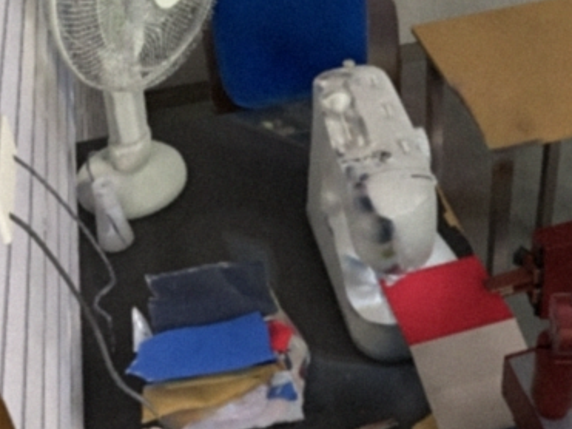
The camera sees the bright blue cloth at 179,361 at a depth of 118.6 cm.
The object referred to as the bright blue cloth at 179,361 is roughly 17.4 cm long.
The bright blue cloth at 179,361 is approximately 6.6 cm in width.
